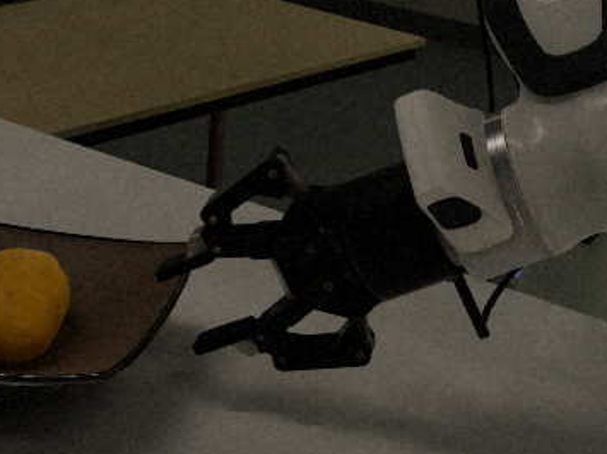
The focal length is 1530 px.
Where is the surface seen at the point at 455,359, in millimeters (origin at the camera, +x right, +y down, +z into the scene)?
(103, 90, 1037)

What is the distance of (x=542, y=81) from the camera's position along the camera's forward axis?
0.827 meters

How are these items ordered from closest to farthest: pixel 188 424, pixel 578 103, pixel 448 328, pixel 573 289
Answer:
1. pixel 578 103
2. pixel 188 424
3. pixel 448 328
4. pixel 573 289

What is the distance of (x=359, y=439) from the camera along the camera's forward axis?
92.3cm

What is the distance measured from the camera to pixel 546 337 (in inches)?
42.60

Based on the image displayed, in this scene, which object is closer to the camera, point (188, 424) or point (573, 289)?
point (188, 424)

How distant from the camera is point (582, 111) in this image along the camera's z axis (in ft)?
2.685

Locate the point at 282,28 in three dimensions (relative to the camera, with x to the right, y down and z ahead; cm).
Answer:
(-2.8, -27.2, 209.5)

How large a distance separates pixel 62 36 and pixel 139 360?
3.424 feet

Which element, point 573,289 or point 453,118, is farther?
point 573,289

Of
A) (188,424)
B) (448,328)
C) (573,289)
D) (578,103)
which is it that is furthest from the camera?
(573,289)

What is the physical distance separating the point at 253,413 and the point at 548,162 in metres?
0.251

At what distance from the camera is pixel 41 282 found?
927 millimetres

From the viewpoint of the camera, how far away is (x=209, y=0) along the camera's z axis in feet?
7.254

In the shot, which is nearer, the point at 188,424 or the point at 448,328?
the point at 188,424

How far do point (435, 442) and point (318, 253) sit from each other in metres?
0.140

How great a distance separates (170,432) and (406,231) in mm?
193

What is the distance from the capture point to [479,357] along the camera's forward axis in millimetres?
1043

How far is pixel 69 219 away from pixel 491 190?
1.609ft

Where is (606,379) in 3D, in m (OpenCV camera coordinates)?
(0.203, 0.102, 1.026)

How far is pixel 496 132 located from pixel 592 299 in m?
0.532

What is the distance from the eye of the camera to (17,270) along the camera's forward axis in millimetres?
923

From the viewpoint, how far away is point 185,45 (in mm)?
1973
